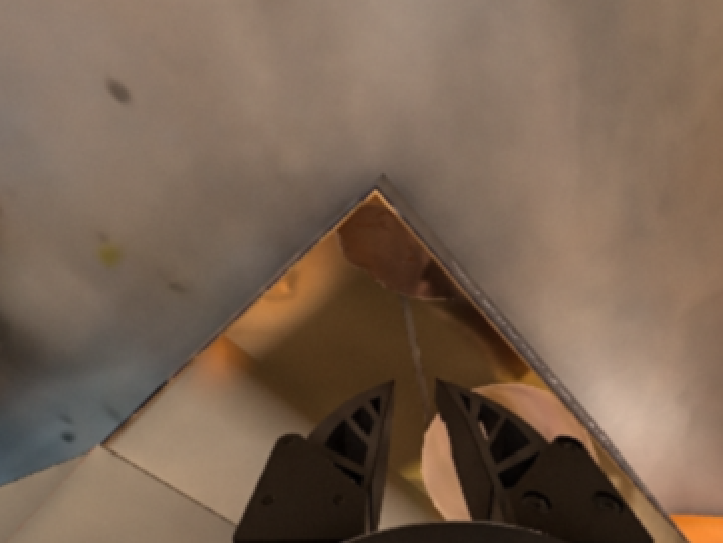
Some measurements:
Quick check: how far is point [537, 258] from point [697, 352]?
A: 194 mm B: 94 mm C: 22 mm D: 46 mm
B
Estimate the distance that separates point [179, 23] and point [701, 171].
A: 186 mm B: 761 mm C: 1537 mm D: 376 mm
A
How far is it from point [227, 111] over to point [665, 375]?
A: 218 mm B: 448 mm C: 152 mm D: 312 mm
A
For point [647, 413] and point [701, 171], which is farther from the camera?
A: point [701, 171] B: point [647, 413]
B
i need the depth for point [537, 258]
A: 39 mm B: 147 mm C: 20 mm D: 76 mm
B
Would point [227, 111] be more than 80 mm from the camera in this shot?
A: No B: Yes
B
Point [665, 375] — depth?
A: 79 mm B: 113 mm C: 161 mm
C
